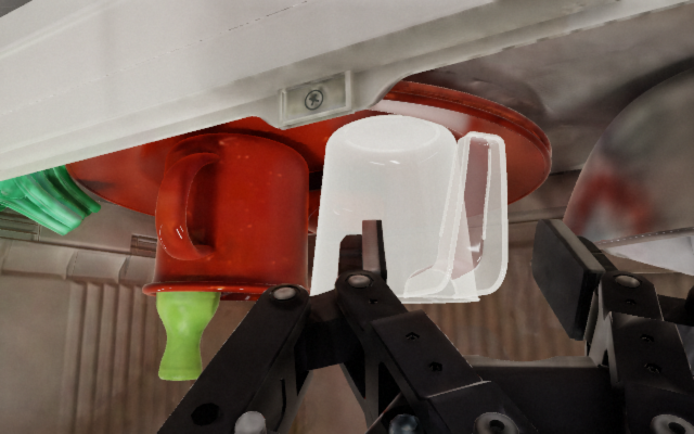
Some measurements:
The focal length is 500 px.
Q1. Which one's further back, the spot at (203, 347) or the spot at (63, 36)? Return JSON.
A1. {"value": "spot at (203, 347)"}

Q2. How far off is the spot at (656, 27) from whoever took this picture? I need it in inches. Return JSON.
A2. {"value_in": 7.0}

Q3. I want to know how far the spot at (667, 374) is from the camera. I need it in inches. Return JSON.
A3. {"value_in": 3.4}

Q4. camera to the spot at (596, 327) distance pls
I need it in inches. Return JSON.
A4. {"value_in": 4.6}

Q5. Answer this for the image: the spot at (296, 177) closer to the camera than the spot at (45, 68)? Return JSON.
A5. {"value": false}

